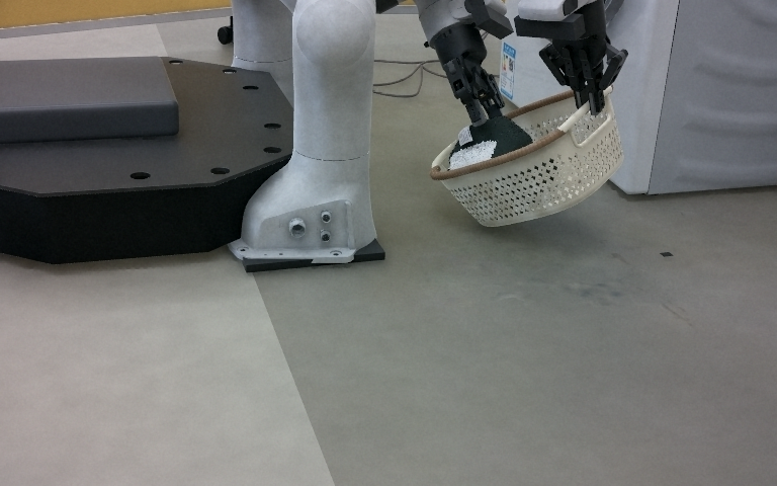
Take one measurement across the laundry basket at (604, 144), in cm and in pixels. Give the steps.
Physical size: about 26.3 cm
Edges: (453, 194), (617, 128)
Apparent size = sqrt((617 - 453)^2 + (194 - 128)^2) = 177 px
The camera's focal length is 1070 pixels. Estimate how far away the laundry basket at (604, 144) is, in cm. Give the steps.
Depth = focal length * physical size / apparent size = 1070 * 26.3 / 177 = 159.0 cm
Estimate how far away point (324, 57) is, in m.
1.358
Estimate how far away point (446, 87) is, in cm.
234.5
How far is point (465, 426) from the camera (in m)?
1.181
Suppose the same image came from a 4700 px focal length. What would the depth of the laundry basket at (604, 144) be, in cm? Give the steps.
Depth = focal length * physical size / apparent size = 4700 * 26.3 / 177 = 698.4 cm
